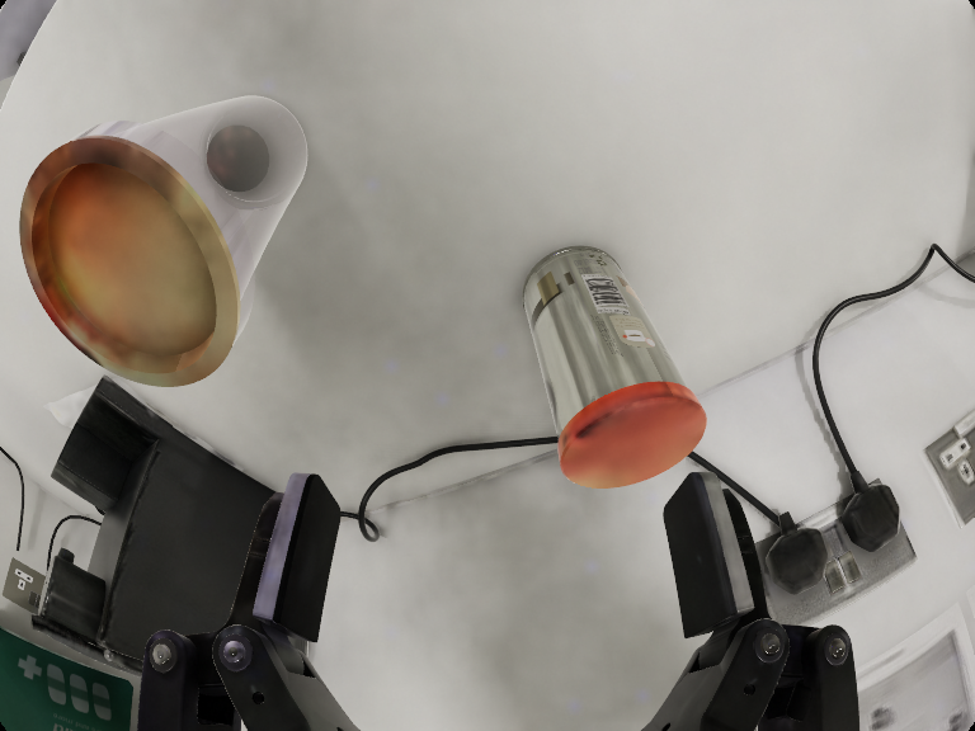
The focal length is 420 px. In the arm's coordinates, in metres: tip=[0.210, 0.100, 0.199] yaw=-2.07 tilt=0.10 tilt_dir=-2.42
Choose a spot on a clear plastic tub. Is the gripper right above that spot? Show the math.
Clear plastic tub: pixel (269, 163)
Going straight down, the gripper lands at: (466, 194)
Gap right in the image ≈ -0.083 m
Gap up in the image ≈ 0.050 m
Image right, in the arm's axes = (cos(yaw), sin(yaw)) = (cos(-2.07), sin(-2.07)) = (-0.479, -0.878)
Image up, in the arm's axes = (-sin(yaw), cos(yaw)) = (0.878, -0.479)
Move = gap right × image right + gap up × image up = -0.083 × (-0.479, -0.878) + 0.050 × (0.878, -0.479) = (0.084, 0.049) m
Goal = tip + move = (0.210, 0.100) + (0.084, 0.049) = (0.294, 0.149) m
Length of the move = √(0.084² + 0.049²) = 0.097 m
Lined up (within 0.02 m)? 0.097 ≥ 0.02, so no
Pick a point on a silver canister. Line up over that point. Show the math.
Silver canister: pixel (566, 312)
Going straight down, the gripper lands at: (466, 194)
Gap right in the image ≈ 0.050 m
Gap up in the image ≈ -0.046 m
Image right, in the arm's axes = (cos(yaw), sin(yaw)) = (cos(-2.07), sin(-2.07)) = (-0.479, -0.878)
Image up, in the arm's axes = (-sin(yaw), cos(yaw)) = (0.878, -0.479)
Move = gap right × image right + gap up × image up = 0.050 × (-0.479, -0.878) + (-0.046) × (0.878, -0.479) = (-0.064, -0.022) m
Goal = tip + move = (0.210, 0.100) + (-0.064, -0.022) = (0.146, 0.078) m
Length of the move = √((-0.064)² + (-0.022)²) = 0.068 m
Lined up already (within 0.02 m)? 0.068 ≥ 0.02, so no
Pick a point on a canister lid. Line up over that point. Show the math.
Canister lid: pixel (649, 439)
Going straight down, the gripper lands at: (466, 194)
Gap right in the image ≈ 0.078 m
Gap up in the image ≈ -0.066 m
Image right, in the arm's axes = (cos(yaw), sin(yaw)) = (cos(-2.07), sin(-2.07)) = (-0.479, -0.878)
Image up, in the arm's axes = (-sin(yaw), cos(yaw)) = (0.878, -0.479)
Move = gap right × image right + gap up × image up = 0.078 × (-0.479, -0.878) + (-0.066) × (0.878, -0.479) = (-0.095, -0.037) m
Goal = tip + move = (0.210, 0.100) + (-0.095, -0.037) = (0.115, 0.063) m
Length of the move = √((-0.095)² + (-0.037)²) = 0.102 m
Lined up already (within 0.02 m)? 0.102 ≥ 0.02, so no
